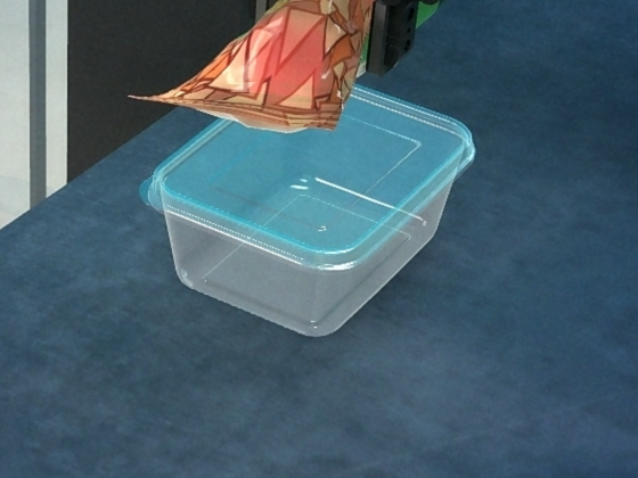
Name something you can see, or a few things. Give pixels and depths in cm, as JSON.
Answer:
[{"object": "clear plastic container", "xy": [235, 272], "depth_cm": 98.3}]

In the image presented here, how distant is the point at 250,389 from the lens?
0.95m

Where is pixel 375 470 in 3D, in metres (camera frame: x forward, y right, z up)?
(0.916, 0.024, -0.097)

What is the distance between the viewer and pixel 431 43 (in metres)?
1.23

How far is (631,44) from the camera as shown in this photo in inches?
48.81

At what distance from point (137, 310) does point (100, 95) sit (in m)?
0.57

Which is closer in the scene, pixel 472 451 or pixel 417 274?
pixel 472 451

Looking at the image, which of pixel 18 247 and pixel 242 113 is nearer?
pixel 242 113

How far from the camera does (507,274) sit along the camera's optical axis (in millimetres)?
1042

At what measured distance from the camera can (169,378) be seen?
95.8cm

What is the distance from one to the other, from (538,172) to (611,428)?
0.677ft

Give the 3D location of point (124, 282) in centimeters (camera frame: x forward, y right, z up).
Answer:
(101.5, -9.1, -2.0)

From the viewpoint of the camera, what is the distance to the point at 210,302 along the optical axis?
1.01 metres

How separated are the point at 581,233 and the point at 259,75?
0.22m

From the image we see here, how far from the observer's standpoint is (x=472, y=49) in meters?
1.22

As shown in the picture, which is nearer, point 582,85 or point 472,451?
point 472,451

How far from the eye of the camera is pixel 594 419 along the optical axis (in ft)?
3.13

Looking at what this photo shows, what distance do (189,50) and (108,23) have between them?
0.07 m
